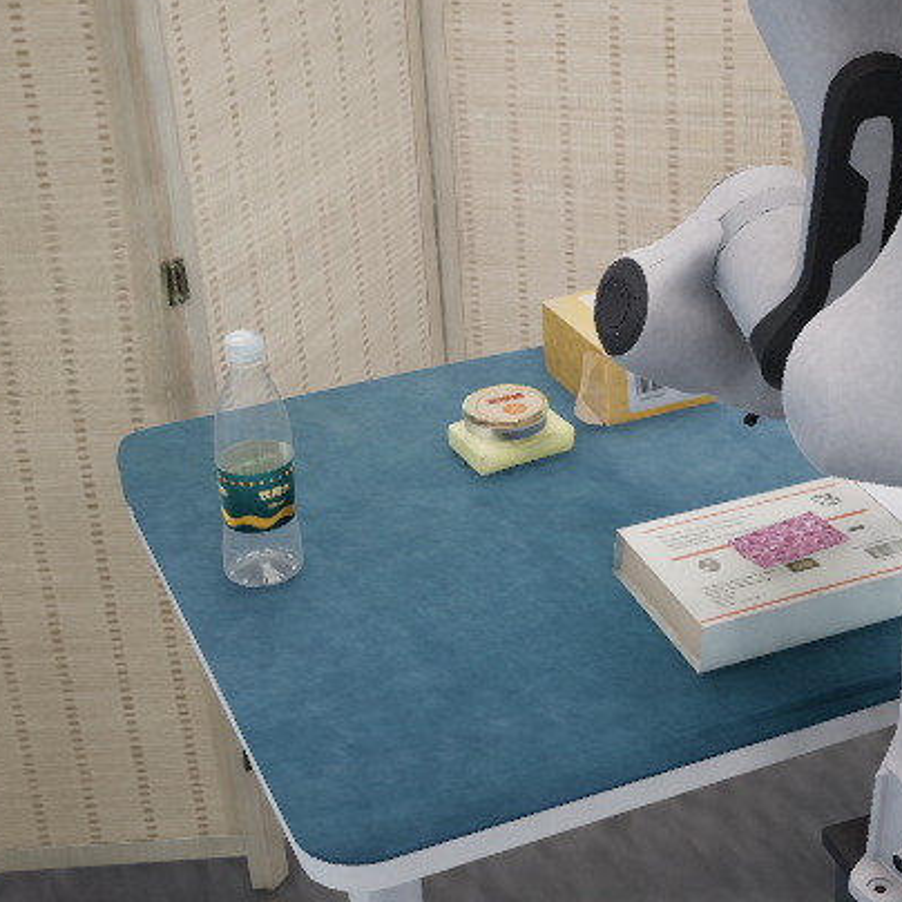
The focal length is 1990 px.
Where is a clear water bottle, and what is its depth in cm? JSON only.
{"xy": [271, 545], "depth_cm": 158.1}
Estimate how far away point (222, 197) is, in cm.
205.6
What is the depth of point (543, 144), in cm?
241.0
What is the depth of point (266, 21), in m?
2.081
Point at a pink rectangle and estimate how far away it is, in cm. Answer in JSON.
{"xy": [789, 534], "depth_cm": 157.4}
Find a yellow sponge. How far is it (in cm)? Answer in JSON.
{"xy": [516, 449], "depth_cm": 176.7}
